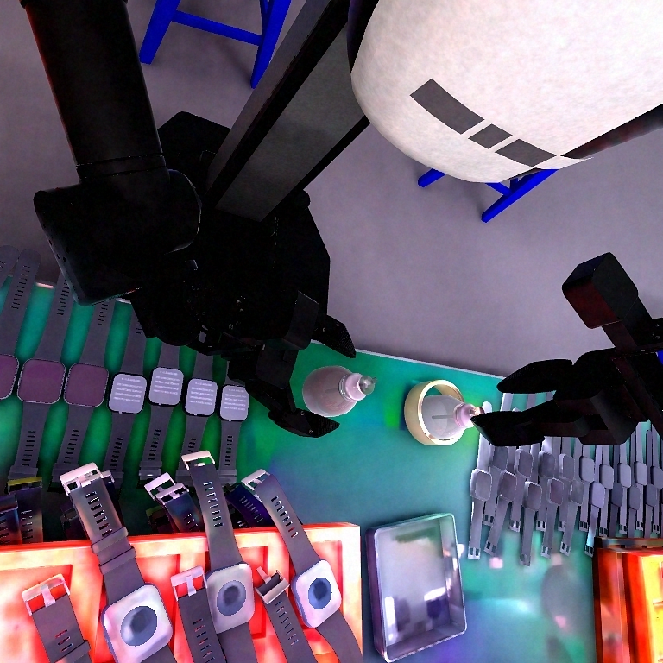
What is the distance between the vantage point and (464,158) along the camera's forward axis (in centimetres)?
40.5

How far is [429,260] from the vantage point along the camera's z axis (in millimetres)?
1839

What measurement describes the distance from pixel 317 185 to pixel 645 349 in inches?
54.79

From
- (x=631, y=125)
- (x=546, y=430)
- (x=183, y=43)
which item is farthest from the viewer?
(x=183, y=43)

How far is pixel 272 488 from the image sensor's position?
404 millimetres

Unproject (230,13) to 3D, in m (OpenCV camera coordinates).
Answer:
(-0.333, -1.052, 1.602)

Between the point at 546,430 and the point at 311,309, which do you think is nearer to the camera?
the point at 311,309

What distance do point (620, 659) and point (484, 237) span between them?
1549 millimetres

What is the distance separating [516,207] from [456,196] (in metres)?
0.369

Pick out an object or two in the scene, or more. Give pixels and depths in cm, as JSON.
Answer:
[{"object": "bottle", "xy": [321, 381], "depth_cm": 61.5}, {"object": "watch", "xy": [50, 369], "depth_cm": 49.9}, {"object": "metal tray", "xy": [428, 547], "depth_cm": 69.9}]

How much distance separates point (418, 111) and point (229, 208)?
2.291 ft

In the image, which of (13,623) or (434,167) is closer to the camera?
(13,623)

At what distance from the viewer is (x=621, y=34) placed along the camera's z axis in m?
0.267

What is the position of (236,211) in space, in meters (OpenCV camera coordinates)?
(-0.199, -0.249, 1.011)

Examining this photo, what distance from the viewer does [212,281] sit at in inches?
42.74

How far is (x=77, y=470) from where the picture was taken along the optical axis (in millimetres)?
335

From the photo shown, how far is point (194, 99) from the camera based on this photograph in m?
1.476

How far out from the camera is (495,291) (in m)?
1.994
